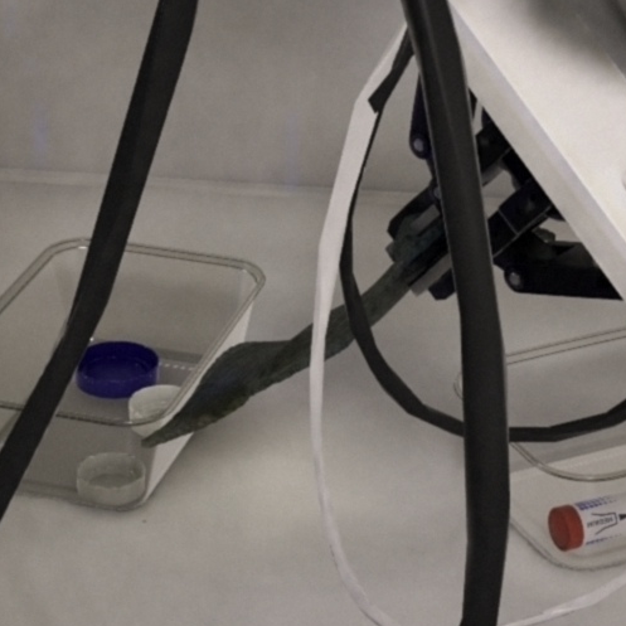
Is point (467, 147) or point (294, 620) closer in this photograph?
point (467, 147)

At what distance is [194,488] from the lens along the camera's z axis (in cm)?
107.9

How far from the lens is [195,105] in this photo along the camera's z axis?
1344 millimetres

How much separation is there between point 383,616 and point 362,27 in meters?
0.642

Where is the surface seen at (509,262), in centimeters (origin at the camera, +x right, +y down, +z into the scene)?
(7.2, -1.9, 88.6)

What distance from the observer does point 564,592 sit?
1.009 meters

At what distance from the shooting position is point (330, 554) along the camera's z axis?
1032 mm

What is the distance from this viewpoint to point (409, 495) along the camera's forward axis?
1.075 m

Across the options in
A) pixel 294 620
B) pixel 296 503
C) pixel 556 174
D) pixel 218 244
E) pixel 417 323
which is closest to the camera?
pixel 556 174

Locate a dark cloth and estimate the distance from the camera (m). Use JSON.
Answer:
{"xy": [228, 384], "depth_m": 0.941}

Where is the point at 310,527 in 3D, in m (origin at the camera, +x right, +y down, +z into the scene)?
(-0.001, 0.093, 1.052)

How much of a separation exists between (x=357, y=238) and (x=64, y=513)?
0.312 meters

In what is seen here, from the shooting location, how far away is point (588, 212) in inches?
28.96

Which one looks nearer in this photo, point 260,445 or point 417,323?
point 260,445

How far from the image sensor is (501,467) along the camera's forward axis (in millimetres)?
388

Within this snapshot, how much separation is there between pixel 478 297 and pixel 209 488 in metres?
0.712

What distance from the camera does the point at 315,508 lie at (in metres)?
1.065
